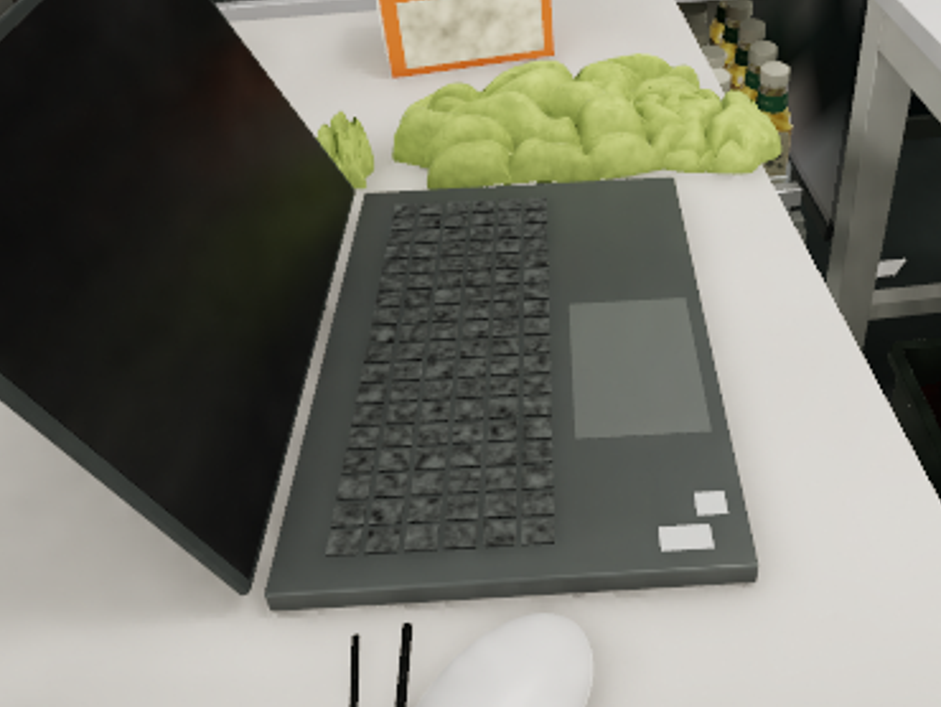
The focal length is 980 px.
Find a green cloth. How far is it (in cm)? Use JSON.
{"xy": [545, 102], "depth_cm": 78.3}
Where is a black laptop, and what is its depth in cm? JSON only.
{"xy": [164, 283], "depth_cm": 47.7}
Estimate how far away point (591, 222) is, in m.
0.685
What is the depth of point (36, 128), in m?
0.435
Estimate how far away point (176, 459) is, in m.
0.439
